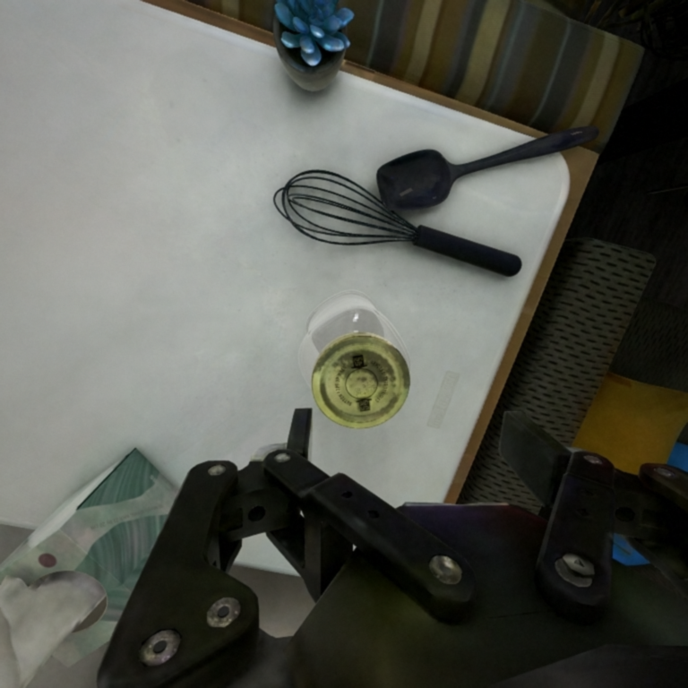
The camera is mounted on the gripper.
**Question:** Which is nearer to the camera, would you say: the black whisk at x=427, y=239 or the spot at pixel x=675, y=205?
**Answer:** The black whisk at x=427, y=239 is closer to the camera.

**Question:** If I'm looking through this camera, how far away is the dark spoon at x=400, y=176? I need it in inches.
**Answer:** About 13.9in from the camera.

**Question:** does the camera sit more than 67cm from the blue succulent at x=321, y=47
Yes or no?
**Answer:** No

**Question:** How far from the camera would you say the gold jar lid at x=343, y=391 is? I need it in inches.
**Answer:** I'd say 9.2in.

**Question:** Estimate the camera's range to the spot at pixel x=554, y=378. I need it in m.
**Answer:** It's about 0.488m away.

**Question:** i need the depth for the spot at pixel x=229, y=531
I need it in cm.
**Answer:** Approximately 10.1cm.

